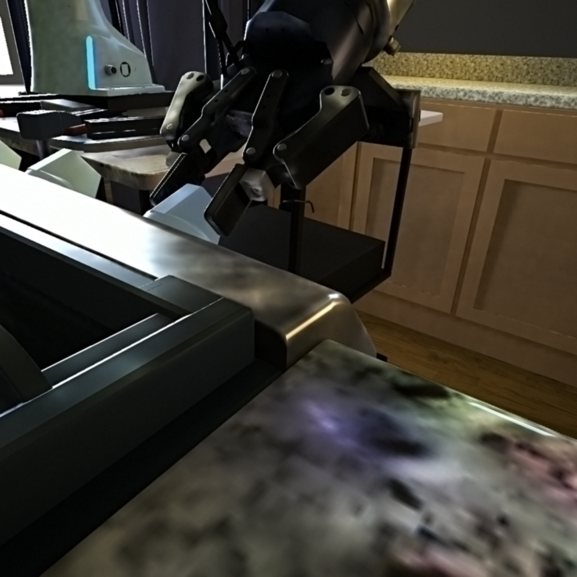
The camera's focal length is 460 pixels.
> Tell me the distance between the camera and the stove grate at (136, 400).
11.3 centimeters
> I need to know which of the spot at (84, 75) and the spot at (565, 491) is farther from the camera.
the spot at (84, 75)
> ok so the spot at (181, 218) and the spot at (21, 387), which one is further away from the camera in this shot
the spot at (181, 218)
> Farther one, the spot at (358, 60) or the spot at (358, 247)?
the spot at (358, 247)
